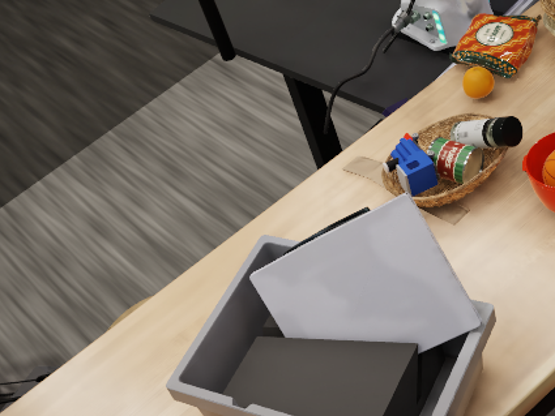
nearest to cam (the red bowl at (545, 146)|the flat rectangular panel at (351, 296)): the flat rectangular panel
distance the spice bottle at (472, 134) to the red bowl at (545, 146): 0.4 ft
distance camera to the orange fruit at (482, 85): 5.9 ft
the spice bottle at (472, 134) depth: 5.5 ft
